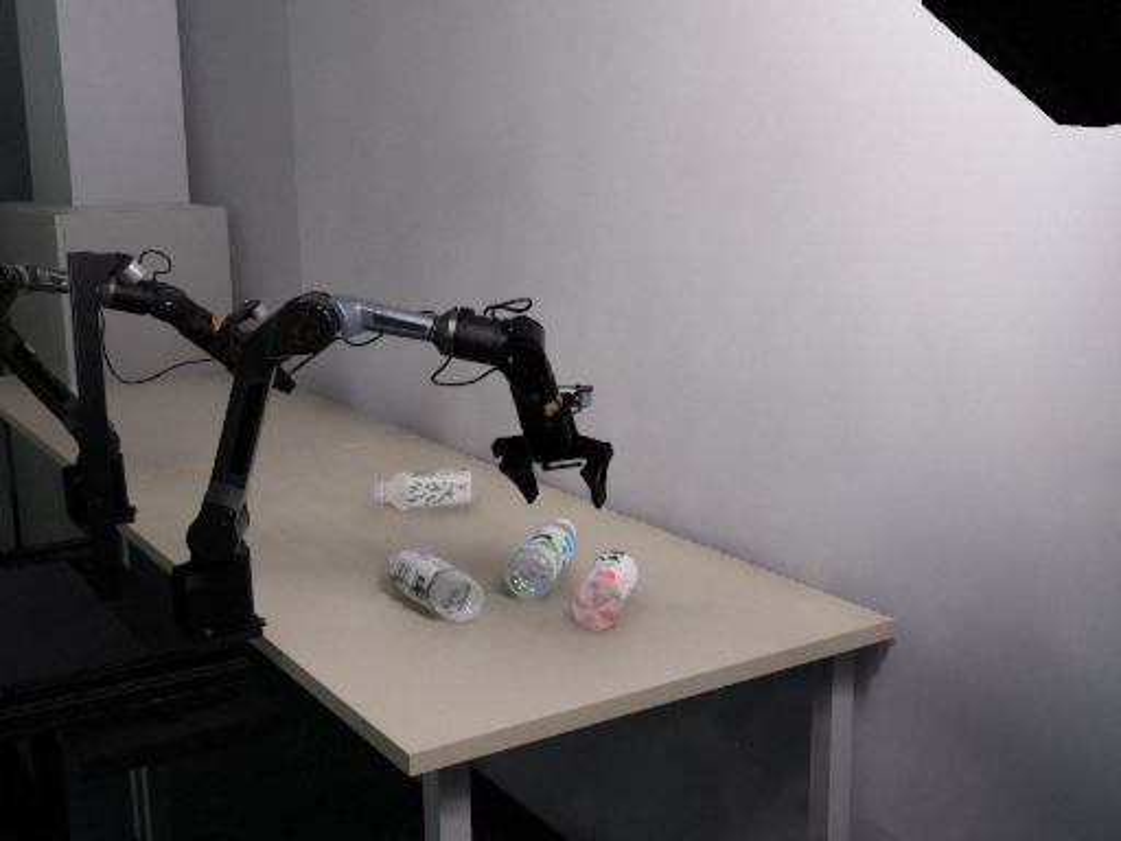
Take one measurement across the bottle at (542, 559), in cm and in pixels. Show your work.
Real size ~ 5.7 cm
Edge pixels: (526, 545), (557, 573)
Size in the image = sqrt((557 - 526)**2 + (573 - 545)**2) = 42 px
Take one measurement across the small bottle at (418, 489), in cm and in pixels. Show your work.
Real size ~ 16.6 cm
Edge pixels: (381, 492), (479, 486)
Size in the image = sqrt((479 - 381)**2 + (492 - 486)**2) = 98 px
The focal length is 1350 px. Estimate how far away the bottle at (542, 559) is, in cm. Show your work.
Distance = focal length * real size / size in the image = 1350 * 5.7 / 42 = 183.2 cm
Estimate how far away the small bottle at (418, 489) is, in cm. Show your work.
Distance = focal length * real size / size in the image = 1350 * 16.6 / 98 = 228.7 cm
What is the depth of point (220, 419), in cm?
308.5
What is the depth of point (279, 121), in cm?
335.0
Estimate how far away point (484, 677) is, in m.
1.584
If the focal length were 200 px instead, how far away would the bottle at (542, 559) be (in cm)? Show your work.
Distance = focal length * real size / size in the image = 200 * 5.7 / 42 = 27.1 cm
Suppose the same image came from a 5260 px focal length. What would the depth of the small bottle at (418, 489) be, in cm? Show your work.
Distance = focal length * real size / size in the image = 5260 * 16.6 / 98 = 891.0 cm
